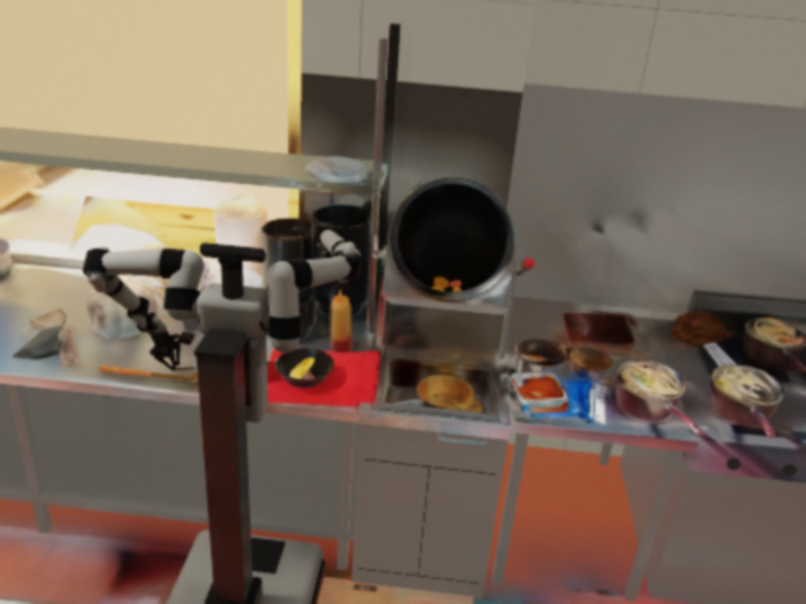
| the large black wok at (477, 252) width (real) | 0.42 m |
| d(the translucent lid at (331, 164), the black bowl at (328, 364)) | 0.72 m |
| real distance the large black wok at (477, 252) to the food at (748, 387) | 1.04 m |
